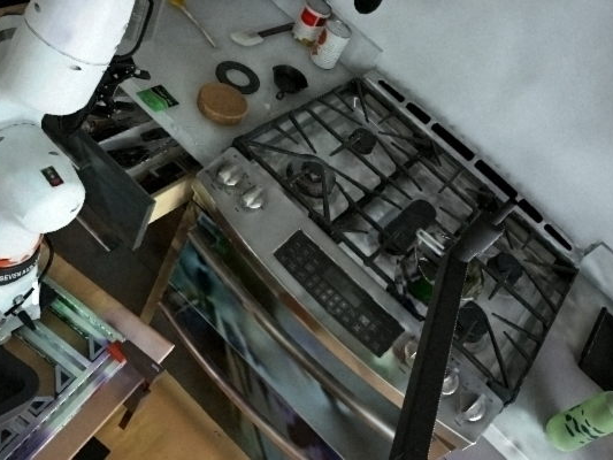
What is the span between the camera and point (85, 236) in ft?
5.912

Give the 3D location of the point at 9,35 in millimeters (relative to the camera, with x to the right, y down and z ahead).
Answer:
(-493, -324, 1002)

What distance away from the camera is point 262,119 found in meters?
1.446

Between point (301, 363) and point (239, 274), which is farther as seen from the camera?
point (239, 274)

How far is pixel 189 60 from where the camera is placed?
1.463 metres

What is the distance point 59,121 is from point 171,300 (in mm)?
740

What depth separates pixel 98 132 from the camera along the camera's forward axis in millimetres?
1388

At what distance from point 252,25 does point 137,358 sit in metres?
1.006

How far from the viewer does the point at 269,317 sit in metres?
1.273

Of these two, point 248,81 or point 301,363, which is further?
point 248,81

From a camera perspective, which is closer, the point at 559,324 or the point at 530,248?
the point at 559,324

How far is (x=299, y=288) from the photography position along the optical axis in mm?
1193

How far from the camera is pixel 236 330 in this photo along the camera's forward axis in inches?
57.70

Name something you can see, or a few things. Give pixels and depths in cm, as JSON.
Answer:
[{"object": "green bottle", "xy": [564, 434], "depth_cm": 118.4}, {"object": "brown round lid", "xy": [225, 108], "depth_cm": 136.7}, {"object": "green packet", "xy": [156, 97], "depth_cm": 133.1}]

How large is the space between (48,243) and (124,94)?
1.853 feet

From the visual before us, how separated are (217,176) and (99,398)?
0.478 meters

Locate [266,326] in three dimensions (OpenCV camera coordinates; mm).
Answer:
(-84, 201, 1271)

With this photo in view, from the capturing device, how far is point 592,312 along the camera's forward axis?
5.024 feet
